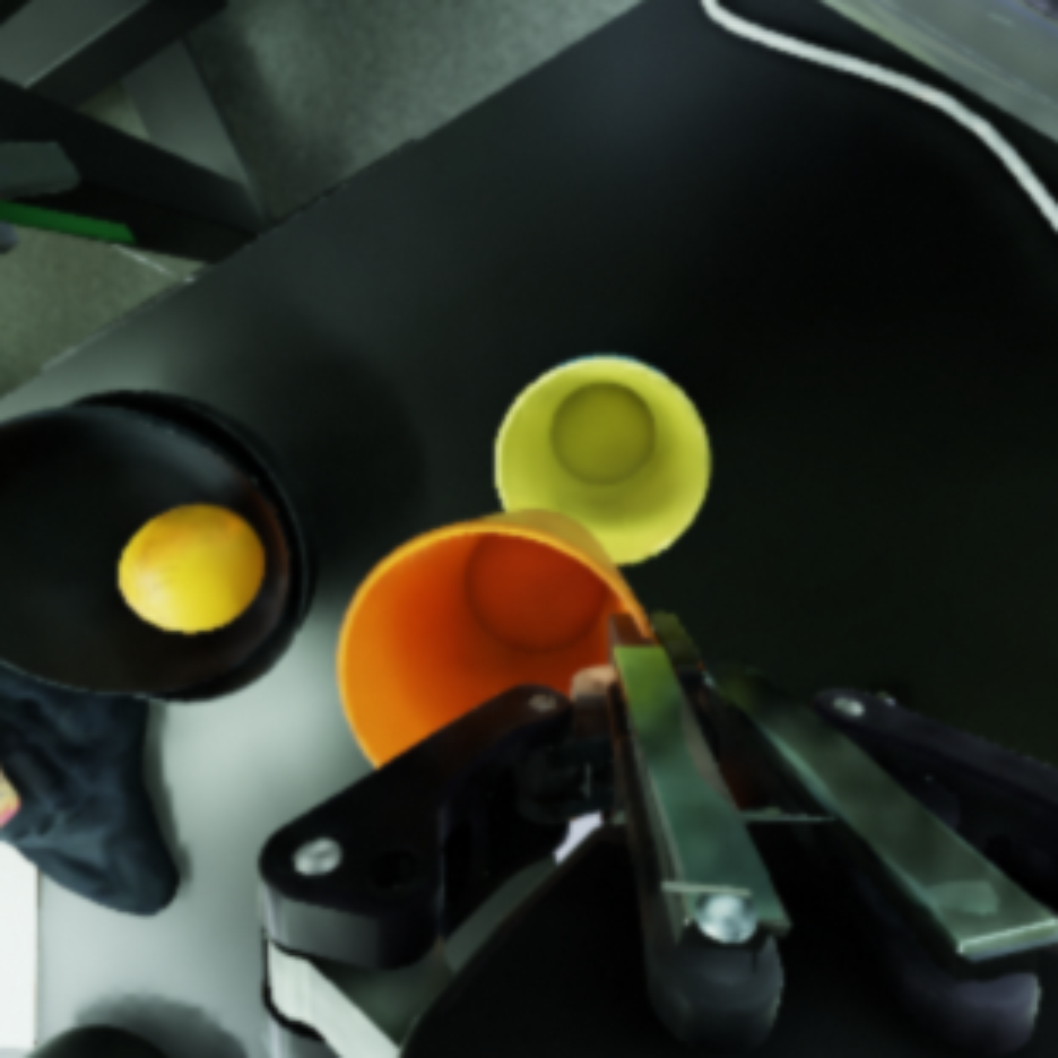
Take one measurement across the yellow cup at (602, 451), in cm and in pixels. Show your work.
Real size ~ 7.6 cm
Opposite edges: (512, 407), (701, 501)
Size in pixels = sqrt((701 - 512)**2 + (501 - 407)**2) = 211 px
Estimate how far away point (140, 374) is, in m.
0.375
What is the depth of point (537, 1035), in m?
0.060
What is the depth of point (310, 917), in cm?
7.3
